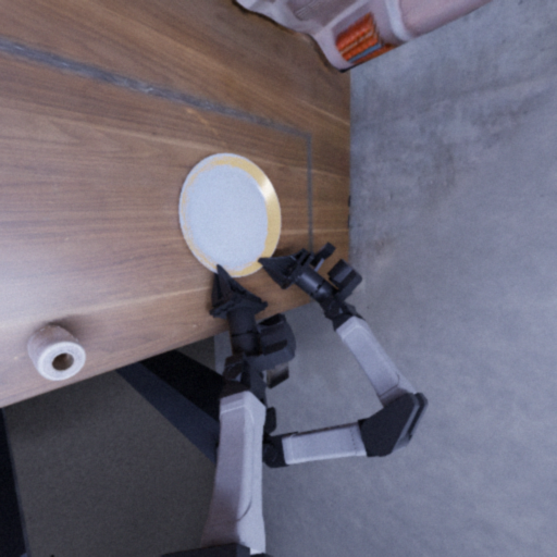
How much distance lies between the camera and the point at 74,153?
42.3 centimetres

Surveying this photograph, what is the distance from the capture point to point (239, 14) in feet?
1.98

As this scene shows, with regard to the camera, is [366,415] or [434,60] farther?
[366,415]

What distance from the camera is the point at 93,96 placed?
1.420 ft

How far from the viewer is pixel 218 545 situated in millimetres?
301

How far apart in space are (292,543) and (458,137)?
189.8cm

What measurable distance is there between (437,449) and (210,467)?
1.41 meters

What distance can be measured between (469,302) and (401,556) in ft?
3.21

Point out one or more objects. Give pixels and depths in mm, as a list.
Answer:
- white spool (66,354): 388 mm
- white plate (227,188): 618 mm

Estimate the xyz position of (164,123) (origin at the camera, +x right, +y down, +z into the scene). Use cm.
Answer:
(-20.4, -27.8, 51.4)

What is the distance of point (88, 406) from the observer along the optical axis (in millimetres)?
1246

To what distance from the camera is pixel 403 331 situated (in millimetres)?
930

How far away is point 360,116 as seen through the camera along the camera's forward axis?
3.049ft

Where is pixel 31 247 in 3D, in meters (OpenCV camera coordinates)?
(-0.344, -0.043, 0.398)

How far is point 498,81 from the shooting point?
69.2 centimetres

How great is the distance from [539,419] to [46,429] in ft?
5.45

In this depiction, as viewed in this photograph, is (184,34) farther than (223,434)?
Yes

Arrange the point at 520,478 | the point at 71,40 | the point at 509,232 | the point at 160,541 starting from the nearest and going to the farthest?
the point at 71,40 < the point at 509,232 < the point at 520,478 < the point at 160,541
